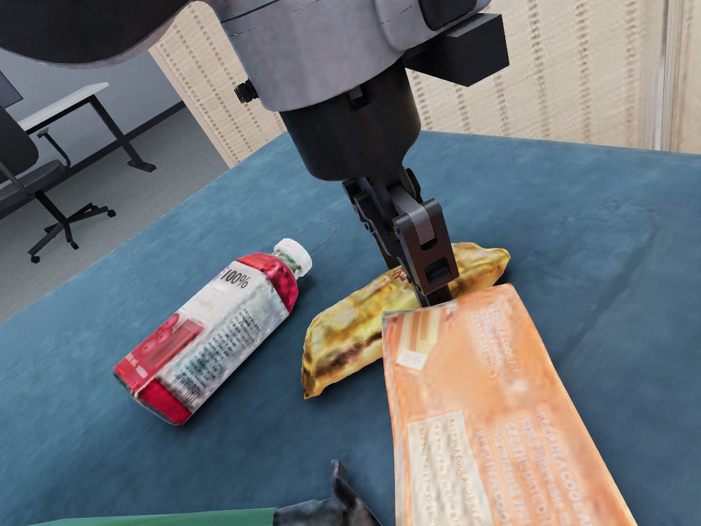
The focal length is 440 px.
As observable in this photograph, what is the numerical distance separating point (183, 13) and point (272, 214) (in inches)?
22.93

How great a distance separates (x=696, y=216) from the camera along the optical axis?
1.049 feet

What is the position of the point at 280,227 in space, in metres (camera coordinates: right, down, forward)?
(-0.086, -0.044, 0.546)

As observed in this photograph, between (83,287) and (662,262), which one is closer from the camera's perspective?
(662,262)

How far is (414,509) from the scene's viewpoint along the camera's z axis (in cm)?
19.1

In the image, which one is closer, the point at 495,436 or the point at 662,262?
the point at 495,436

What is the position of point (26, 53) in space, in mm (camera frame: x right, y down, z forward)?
(-118, -76, 162)

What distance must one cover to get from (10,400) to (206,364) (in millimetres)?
291

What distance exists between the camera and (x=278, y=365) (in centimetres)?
36.5

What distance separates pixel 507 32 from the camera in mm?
650

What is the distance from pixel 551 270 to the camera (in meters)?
0.33

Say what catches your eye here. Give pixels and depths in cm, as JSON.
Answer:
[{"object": "red juice bottle", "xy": [256, 285], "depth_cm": 36.9}]

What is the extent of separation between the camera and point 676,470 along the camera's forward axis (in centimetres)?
21.1

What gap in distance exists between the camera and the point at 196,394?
350 millimetres

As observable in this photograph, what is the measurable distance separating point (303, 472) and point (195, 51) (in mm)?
935

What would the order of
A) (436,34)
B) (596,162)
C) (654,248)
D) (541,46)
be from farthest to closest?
(541,46) → (596,162) → (654,248) → (436,34)

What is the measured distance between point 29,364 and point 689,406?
0.63 m

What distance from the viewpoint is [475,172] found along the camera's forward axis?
47.3 centimetres
